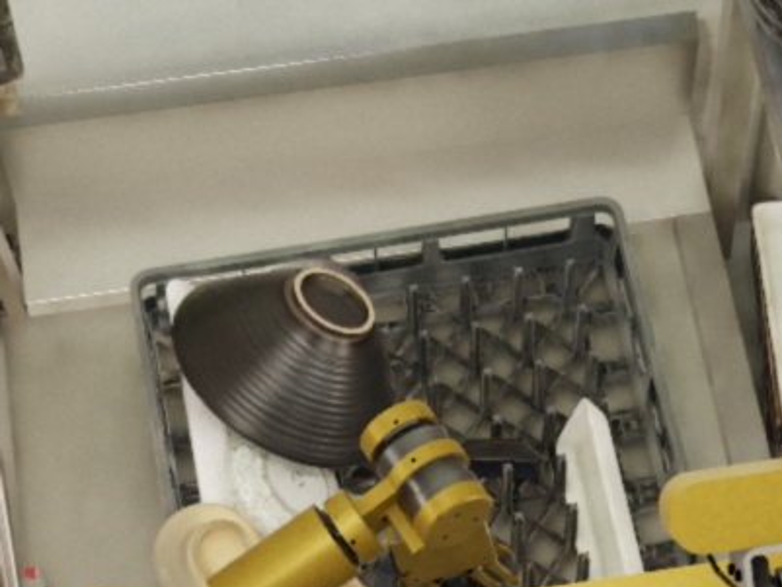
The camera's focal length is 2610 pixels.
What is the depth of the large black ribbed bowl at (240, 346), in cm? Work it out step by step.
True size ≈ 18.9 cm
Opposite edges: (193, 390), (387, 354)
Size in pixels = √((387 - 193)² + (390 - 354)²) = 197 px
Depth = focal length · true size / size in pixels = 2610 · 18.9 / 197 = 250.4 cm
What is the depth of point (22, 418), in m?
2.566
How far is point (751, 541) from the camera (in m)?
1.497
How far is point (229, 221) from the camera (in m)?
2.644
